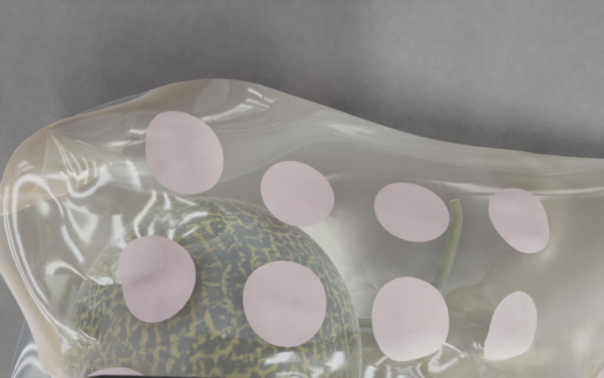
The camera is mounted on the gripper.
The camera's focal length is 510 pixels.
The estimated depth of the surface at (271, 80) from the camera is 0.238 m.
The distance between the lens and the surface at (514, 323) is 0.169 m.
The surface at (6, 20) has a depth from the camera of 0.230 m.
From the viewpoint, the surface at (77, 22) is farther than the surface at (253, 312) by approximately 0.079 m.
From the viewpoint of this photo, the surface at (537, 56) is 0.235 m away.
